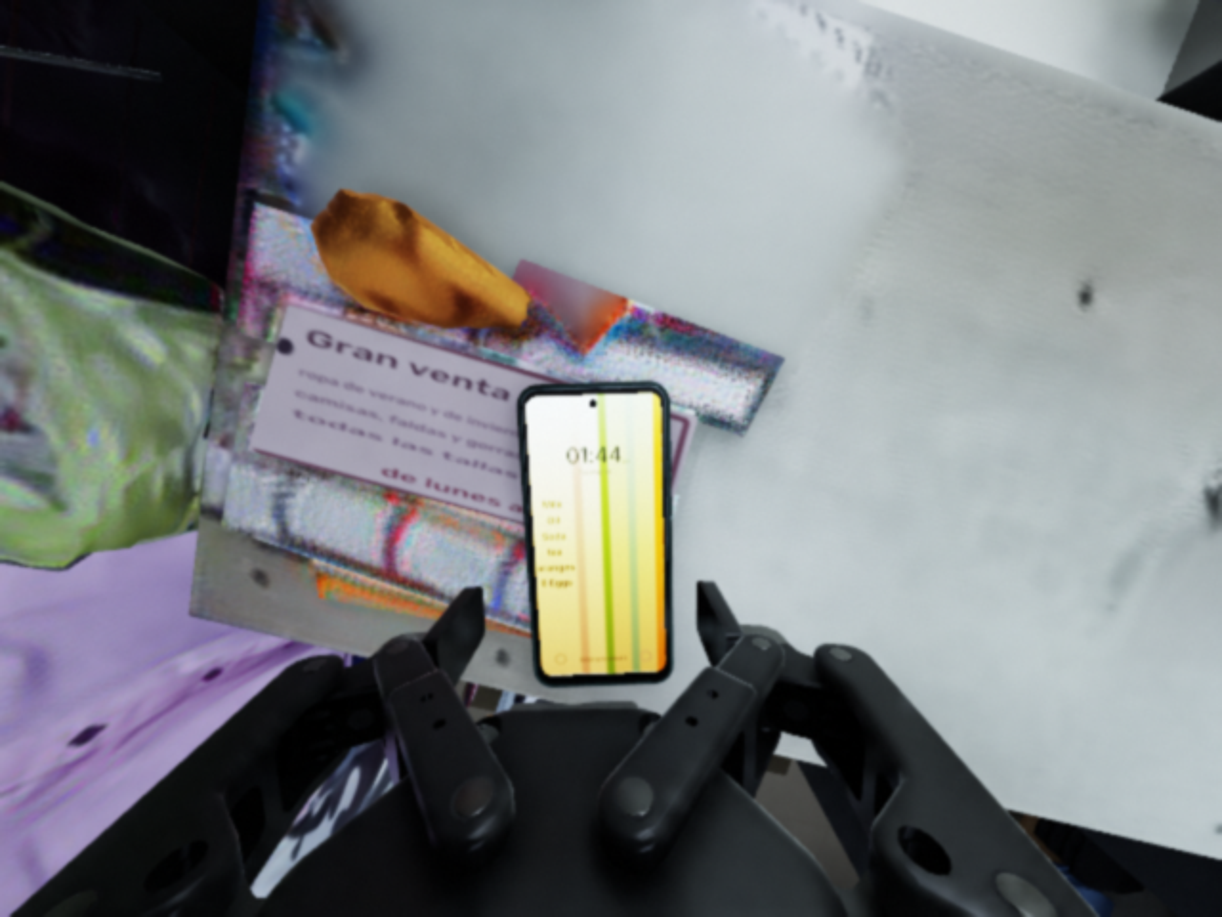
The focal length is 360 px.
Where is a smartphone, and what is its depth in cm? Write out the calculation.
Location: (623, 589)
Edge pixels: (592, 382), (603, 685)
Apparent span = √((603 − 592)² + (685 − 382)²) = 303 px
True span ≈ 17.0 cm
Distance from the camera = focal length × true span / apparent span = 360 × 17.0 / 303 = 20.2 cm
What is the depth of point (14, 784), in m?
0.251
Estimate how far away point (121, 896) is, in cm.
4.8
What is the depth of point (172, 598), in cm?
33.9
